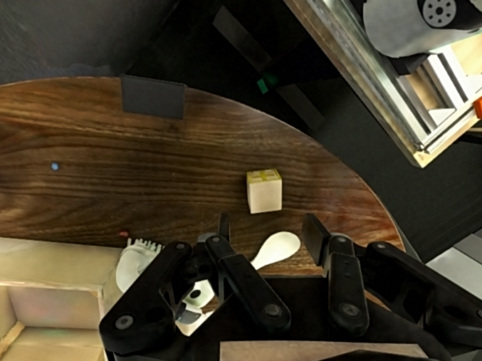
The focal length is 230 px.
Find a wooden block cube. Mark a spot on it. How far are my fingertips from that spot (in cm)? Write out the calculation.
Where the fingertips would meet: at (265, 221), depth ≈ 17.6 cm
Wooden block cube: at (268, 191), depth ≈ 21.0 cm
Forward = object depth − fingertip depth = 21.0 − 17.6 = 3.4 cm
Right of the fingertips ≈ 0.7 cm
Down from the fingertips ≈ -2.6 cm
Distance = √(forward² + right² + down²) = √(3.4² + 0.7² + (-2.6)²) = 4.3 cm
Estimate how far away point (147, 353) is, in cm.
7.6
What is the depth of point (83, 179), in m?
0.221
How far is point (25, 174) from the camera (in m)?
0.215
